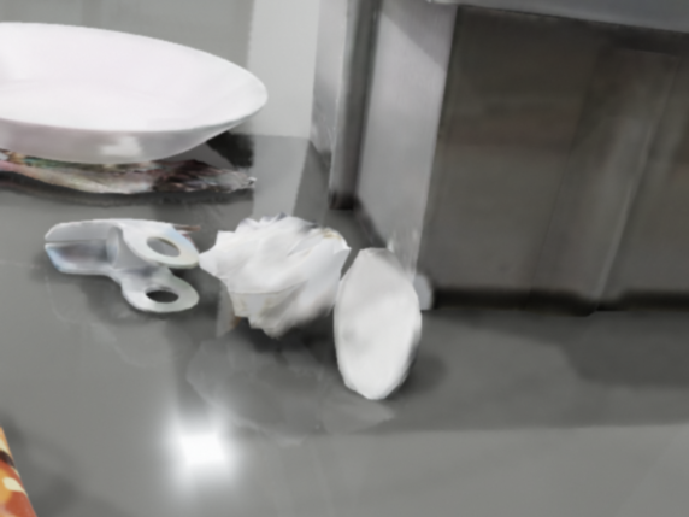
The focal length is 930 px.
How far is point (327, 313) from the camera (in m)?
0.37
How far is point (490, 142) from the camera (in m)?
0.39
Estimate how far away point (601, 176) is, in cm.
40.6
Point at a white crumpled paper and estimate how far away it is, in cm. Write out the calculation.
Pixel: (259, 278)
Edges: (227, 231), (419, 349)
Size in pixels = √((419 − 227)² + (349 − 231)²) = 225 px
Physical size ≈ 9.1 cm
Distance from the camera = focal length × physical size ÷ size in pixels = 930 × 9.1 ÷ 225 = 37.6 cm
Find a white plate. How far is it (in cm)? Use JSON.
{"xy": [89, 82], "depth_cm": 60.8}
